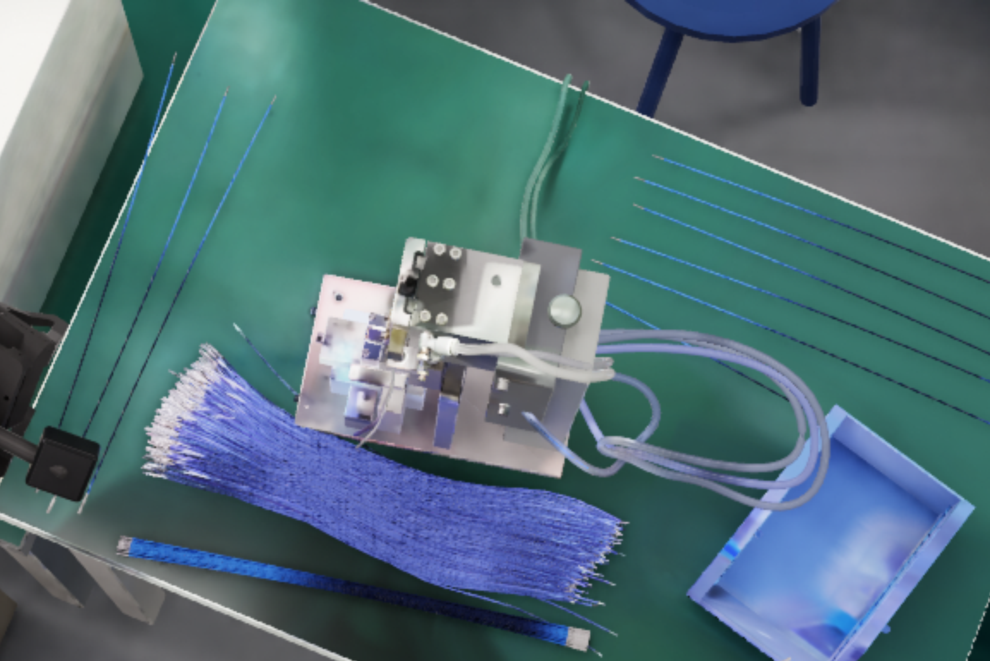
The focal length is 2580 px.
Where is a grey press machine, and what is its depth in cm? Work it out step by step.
Pixel: (500, 301)
Endpoints: (410, 338), (816, 399)
Span in pixels = √((816 − 410)² + (399 − 338)²) = 411 px
True span ≈ 28.9 cm
Distance from the camera = focal length × true span / span in pixels = 2580 × 28.9 / 411 = 181.4 cm
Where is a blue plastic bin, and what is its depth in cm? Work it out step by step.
Pixel: (851, 555)
Endpoints: (760, 649), (905, 455)
Span in pixels = √((905 − 760)² + (649 − 455)²) = 242 px
True span ≈ 18.5 cm
Distance from the camera = focal length × true span / span in pixels = 2580 × 18.5 / 242 = 197.2 cm
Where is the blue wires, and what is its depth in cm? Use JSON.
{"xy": [368, 469], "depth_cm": 199.9}
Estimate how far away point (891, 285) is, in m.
2.070
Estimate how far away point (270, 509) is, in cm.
200.6
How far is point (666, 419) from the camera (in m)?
2.039
